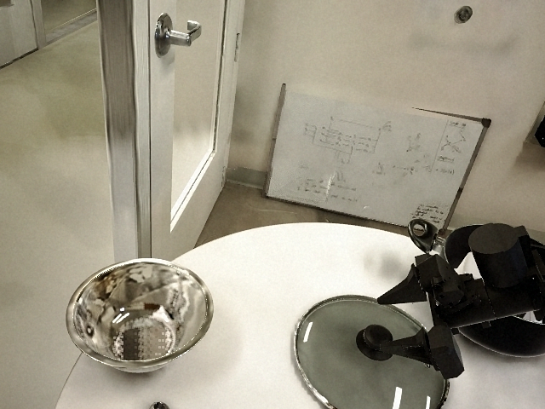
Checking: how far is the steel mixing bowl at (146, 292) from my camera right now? 0.75 meters.
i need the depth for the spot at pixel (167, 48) 1.07 meters.
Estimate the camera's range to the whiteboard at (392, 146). 2.11 meters.
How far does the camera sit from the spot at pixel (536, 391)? 0.74 meters.
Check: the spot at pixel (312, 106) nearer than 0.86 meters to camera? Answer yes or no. No.
